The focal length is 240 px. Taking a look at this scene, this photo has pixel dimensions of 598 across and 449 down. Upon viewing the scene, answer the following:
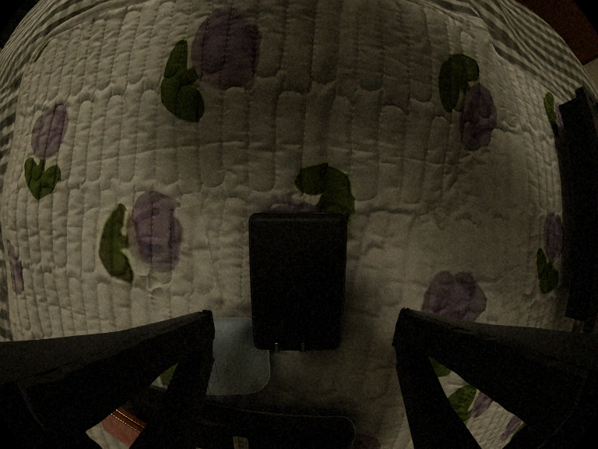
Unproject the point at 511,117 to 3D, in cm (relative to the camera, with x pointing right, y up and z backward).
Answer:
(15.6, 7.9, -11.9)

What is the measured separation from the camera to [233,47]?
104mm

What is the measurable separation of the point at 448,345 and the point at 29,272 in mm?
257

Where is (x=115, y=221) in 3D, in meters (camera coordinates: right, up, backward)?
(-0.122, 0.002, -0.131)

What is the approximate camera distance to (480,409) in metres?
0.112

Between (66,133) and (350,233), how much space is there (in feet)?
0.706

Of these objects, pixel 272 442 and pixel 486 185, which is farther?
pixel 486 185

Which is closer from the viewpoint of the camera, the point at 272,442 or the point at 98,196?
the point at 272,442

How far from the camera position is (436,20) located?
0.096 metres

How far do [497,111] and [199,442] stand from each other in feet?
0.992

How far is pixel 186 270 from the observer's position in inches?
5.50

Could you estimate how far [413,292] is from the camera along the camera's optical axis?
13.3cm

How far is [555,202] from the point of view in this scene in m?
0.121

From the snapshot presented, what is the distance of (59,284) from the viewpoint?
0.118 meters

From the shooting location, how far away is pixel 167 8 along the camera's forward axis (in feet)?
0.318

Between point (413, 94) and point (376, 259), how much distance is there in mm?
98

